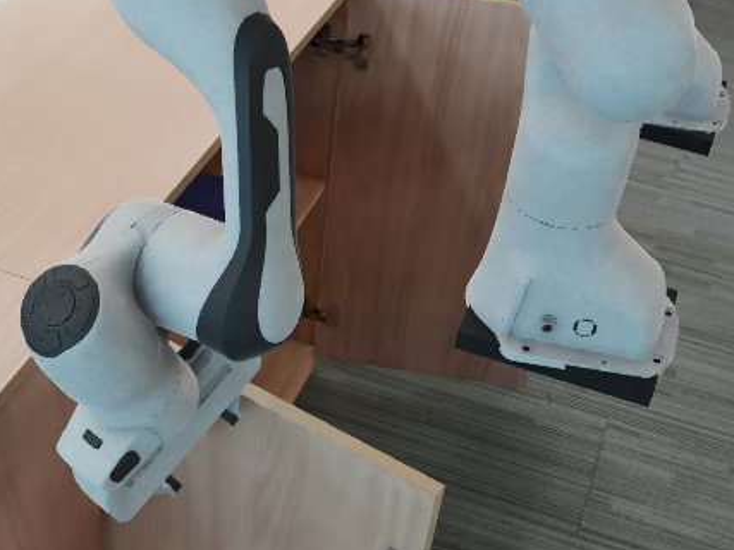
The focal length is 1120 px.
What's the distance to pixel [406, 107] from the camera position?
1.95m
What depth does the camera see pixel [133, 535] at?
1.37m
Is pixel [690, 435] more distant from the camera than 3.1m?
Nope
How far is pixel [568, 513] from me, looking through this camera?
2.14m
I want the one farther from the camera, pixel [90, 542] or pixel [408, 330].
Pixel [408, 330]
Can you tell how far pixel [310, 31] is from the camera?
1.64m
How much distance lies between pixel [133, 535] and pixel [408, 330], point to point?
0.99m
